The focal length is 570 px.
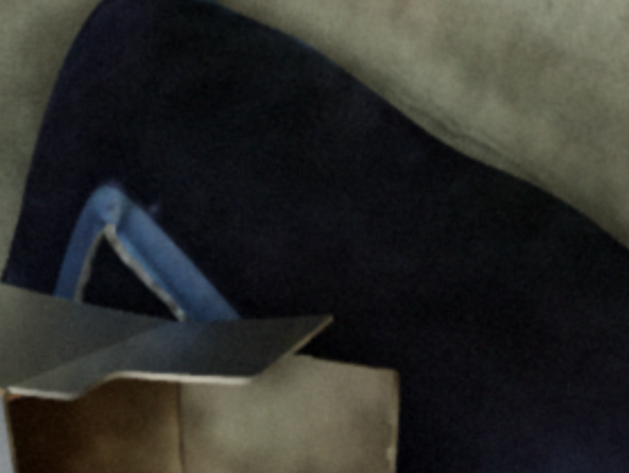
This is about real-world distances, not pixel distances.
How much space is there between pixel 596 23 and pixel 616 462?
169 mm

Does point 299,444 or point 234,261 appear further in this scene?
point 234,261

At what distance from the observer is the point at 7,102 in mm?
299

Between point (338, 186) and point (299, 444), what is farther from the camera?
point (338, 186)

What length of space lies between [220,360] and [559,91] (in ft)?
0.61

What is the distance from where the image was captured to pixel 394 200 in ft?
0.62

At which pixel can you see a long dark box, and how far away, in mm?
[116,444], 173 mm

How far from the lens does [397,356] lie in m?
0.17

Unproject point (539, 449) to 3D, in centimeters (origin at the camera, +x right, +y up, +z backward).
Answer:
(6.7, -6.7, -16.0)

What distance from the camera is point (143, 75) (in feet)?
0.73

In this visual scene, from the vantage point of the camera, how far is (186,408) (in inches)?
6.39

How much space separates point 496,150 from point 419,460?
5.59 inches

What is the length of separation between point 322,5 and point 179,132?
10.5cm

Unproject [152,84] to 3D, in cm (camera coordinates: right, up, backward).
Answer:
(-6.6, 6.0, -22.1)

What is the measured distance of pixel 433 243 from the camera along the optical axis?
181mm

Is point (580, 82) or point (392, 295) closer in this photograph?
point (392, 295)

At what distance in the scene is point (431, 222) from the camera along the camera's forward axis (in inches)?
7.25

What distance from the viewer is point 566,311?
6.82 inches
